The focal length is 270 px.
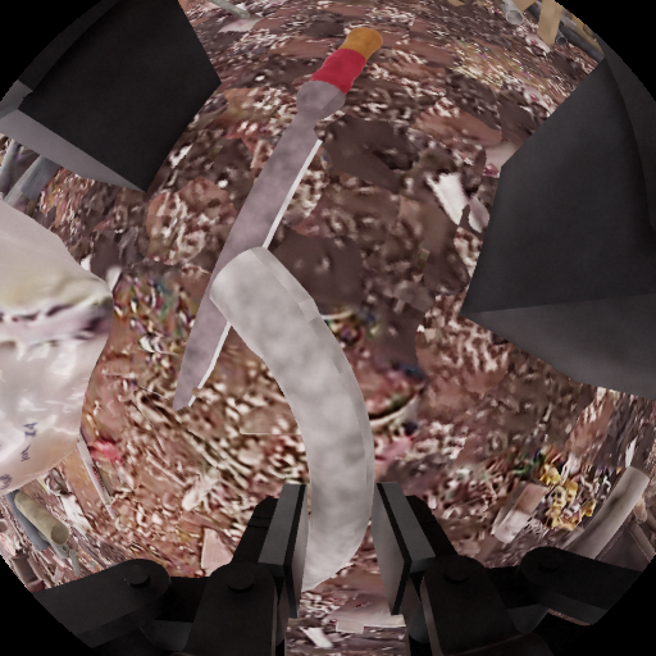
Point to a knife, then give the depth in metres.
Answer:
(201, 358), 0.182 metres

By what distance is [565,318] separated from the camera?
83mm

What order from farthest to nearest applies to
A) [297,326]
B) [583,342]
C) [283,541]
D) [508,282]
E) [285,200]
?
1. [285,200]
2. [508,282]
3. [583,342]
4. [297,326]
5. [283,541]

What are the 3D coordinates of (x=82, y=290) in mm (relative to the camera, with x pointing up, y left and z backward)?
(29, 187, -149)

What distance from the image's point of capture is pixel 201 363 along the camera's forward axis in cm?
18.2

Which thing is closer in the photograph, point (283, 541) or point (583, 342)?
point (283, 541)

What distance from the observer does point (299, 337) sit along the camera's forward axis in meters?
0.065

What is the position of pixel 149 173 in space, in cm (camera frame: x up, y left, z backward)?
(13.7, 15.9, -18.1)

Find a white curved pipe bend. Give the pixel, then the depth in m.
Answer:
(304, 361), 0.065 m

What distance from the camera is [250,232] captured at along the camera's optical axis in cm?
17.5

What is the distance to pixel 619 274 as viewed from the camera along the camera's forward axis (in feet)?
0.156

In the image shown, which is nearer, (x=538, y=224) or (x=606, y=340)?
(x=606, y=340)

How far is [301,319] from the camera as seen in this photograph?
0.067 meters

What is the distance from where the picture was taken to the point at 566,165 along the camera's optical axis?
81 millimetres

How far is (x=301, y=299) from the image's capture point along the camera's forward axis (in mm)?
68

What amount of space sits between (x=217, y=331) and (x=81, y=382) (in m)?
0.169

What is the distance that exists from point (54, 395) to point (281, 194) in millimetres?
255

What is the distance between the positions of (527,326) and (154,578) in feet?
0.563

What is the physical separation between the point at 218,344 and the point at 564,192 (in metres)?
0.223
